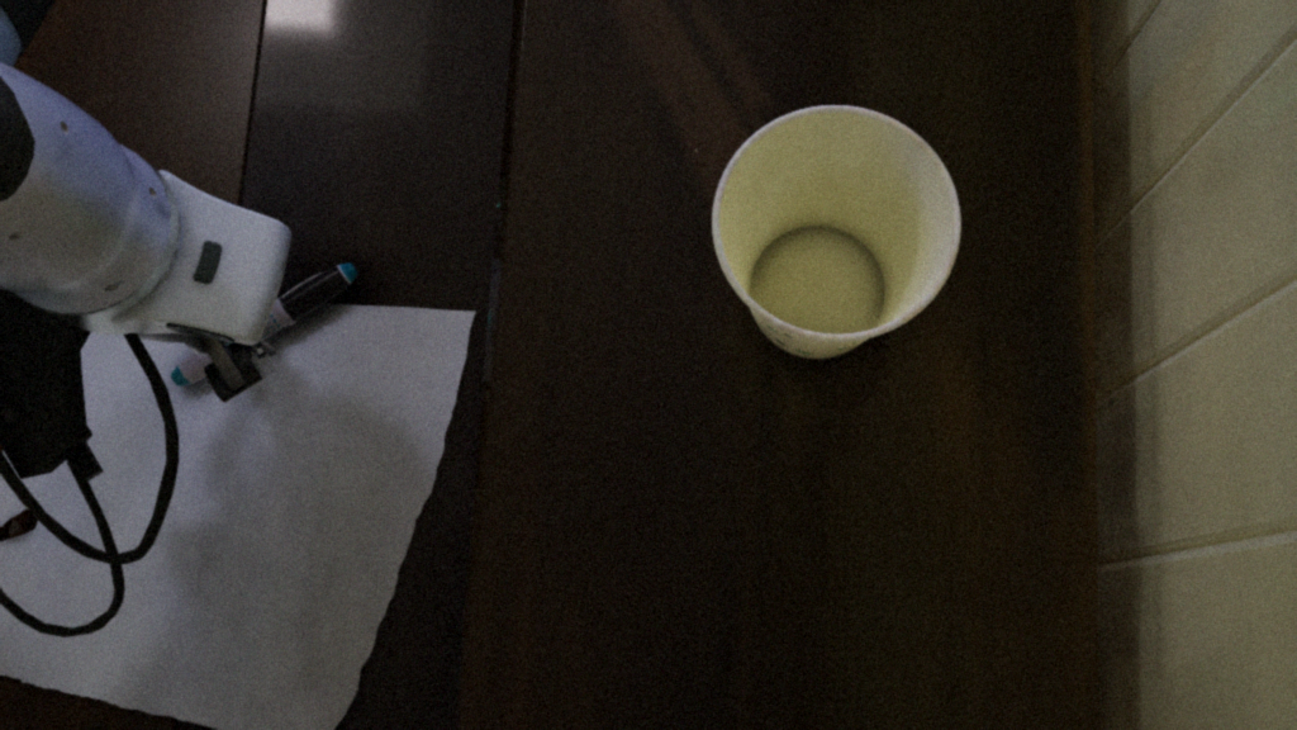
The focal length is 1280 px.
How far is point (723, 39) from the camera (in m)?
0.602
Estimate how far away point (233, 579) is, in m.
0.819
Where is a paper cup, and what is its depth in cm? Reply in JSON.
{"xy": [816, 221], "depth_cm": 57.0}
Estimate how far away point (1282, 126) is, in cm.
44.2
